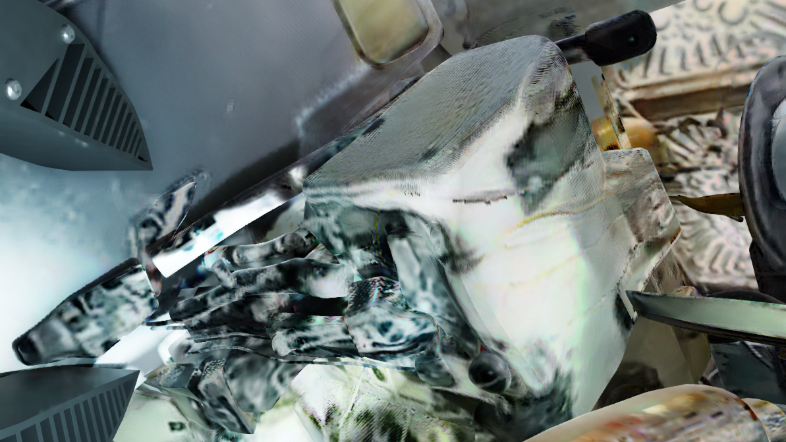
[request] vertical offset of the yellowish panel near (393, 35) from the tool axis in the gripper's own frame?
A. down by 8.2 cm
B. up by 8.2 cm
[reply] B.
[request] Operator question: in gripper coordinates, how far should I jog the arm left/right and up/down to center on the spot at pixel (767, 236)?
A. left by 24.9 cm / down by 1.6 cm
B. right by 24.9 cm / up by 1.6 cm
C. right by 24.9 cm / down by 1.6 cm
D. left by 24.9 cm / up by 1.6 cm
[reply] B.
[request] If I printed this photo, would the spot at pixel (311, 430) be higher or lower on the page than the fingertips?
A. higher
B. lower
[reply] B.
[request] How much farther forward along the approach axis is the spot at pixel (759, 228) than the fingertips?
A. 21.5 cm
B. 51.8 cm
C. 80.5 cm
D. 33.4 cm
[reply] A.
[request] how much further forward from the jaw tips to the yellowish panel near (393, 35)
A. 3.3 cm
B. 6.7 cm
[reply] B.
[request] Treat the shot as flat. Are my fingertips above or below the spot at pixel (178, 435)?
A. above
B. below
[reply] A.
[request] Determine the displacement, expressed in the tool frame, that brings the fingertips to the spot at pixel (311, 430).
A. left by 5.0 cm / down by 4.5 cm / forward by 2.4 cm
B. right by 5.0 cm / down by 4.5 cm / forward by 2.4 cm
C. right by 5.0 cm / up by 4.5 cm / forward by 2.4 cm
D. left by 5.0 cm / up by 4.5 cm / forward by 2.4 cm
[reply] B.
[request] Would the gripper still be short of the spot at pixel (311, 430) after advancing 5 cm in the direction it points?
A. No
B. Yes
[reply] A.
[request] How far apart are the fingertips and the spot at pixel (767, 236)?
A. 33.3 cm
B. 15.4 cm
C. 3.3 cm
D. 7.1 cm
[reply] A.
